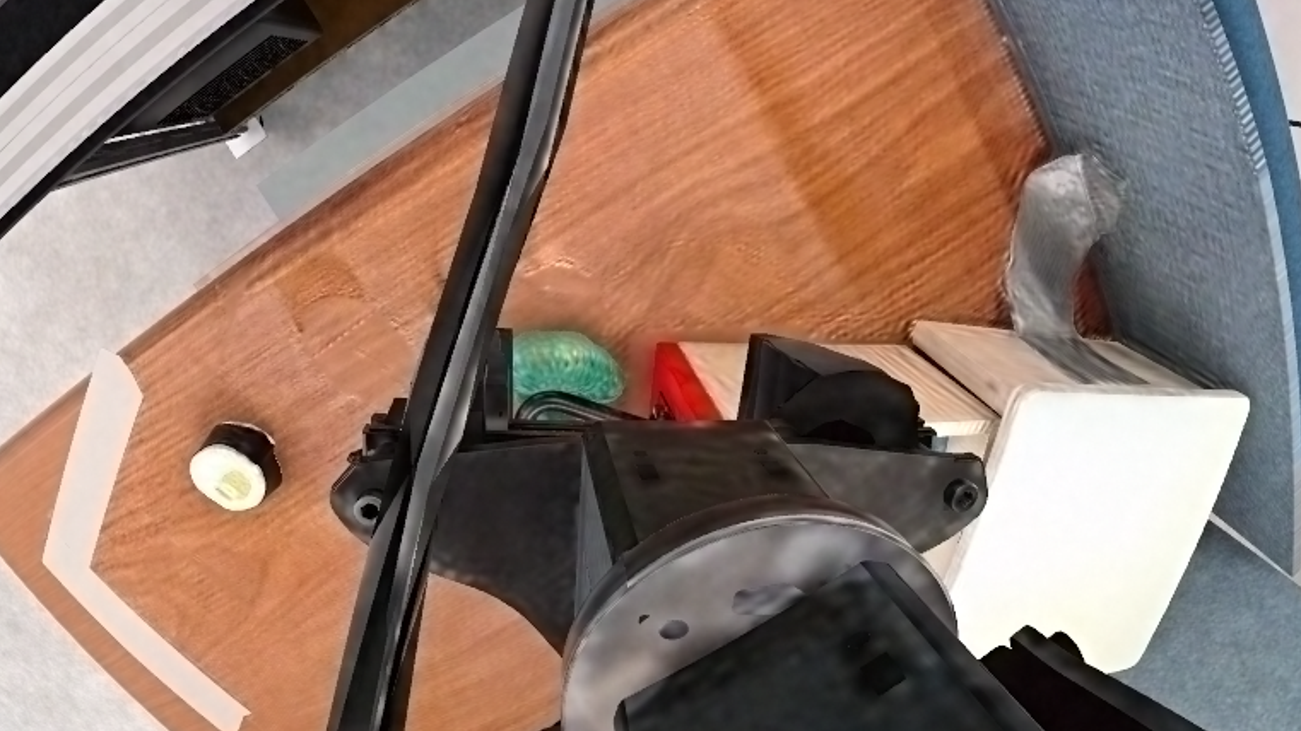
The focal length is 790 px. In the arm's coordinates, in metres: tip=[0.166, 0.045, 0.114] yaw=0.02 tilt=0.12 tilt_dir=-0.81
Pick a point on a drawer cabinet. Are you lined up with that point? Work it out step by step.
Drawer cabinet: pixel (1139, 465)
Where the gripper would land: (571, 235)
Gap right in the image ≈ 0.223 m
Gap up in the image ≈ -0.077 m
Image right, in the arm's axes = (cos(yaw), sin(yaw)) = (cos(0.02), sin(0.02)) = (1.000, 0.020)
Image up, in the arm's axes = (-sin(yaw), cos(yaw)) = (-0.020, 1.000)
Move = gap right × image right + gap up × image up = 0.223 × (1.000, 0.020) + (-0.077) × (-0.020, 1.000) = (0.225, -0.073) m
Goal = tip + move = (0.166, 0.045) + (0.225, -0.073) = (0.391, -0.028) m
Length of the move = √(0.225² + (-0.073)²) = 0.237 m
Lined up (within 0.02 m)? 0.237 ≥ 0.02, so no
